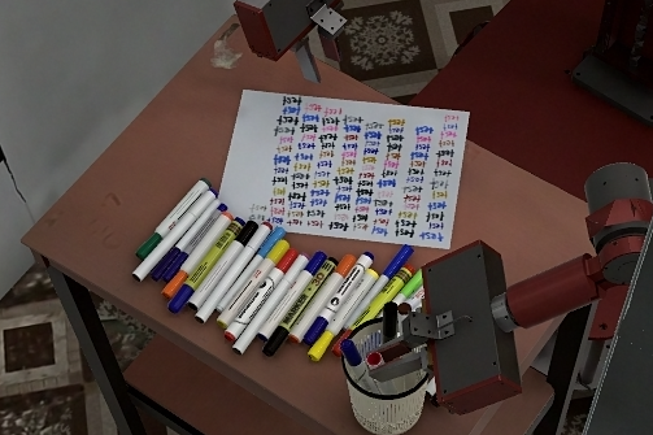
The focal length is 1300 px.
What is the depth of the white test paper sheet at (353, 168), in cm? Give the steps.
Actual size ≈ 29.9 cm
Edge pixels: (227, 155), (459, 180)
Size in the image = sqrt((459 - 227)^2 + (180 - 155)^2) = 233 px
Distance from the camera = focal length * actual size / size in the image = 1300 * 29.9 / 233 = 166.8 cm
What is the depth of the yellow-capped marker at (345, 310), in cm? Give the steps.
Actual size ≈ 13.5 cm
Edge pixels: (311, 359), (374, 271)
Size in the image = sqrt((374 - 311)^2 + (359 - 271)^2) = 108 px
Distance from the camera = focal length * actual size / size in the image = 1300 * 13.5 / 108 = 162.5 cm
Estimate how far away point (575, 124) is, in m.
2.169
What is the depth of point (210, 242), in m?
1.602
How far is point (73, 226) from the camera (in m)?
1.643
